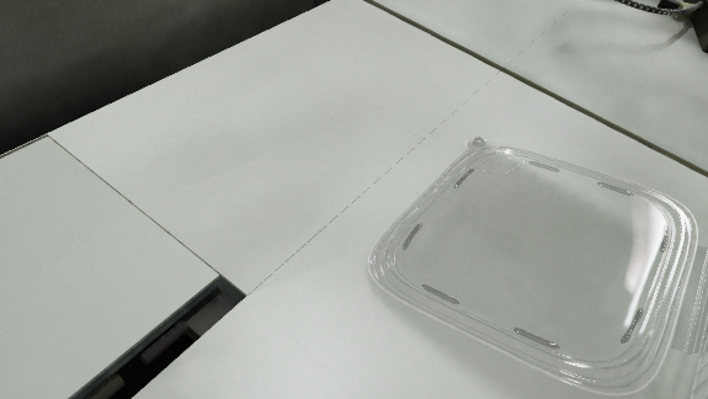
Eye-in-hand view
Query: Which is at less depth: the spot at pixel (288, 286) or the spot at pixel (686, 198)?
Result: The spot at pixel (288, 286).
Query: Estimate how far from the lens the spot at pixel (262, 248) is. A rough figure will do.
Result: 31 centimeters.
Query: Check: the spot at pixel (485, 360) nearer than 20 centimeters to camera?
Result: Nope.
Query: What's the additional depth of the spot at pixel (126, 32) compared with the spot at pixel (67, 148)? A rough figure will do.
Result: 6 centimeters.
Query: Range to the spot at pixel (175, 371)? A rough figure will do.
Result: 25 centimeters.
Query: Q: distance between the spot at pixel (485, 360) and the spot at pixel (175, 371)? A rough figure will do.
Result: 16 centimeters.
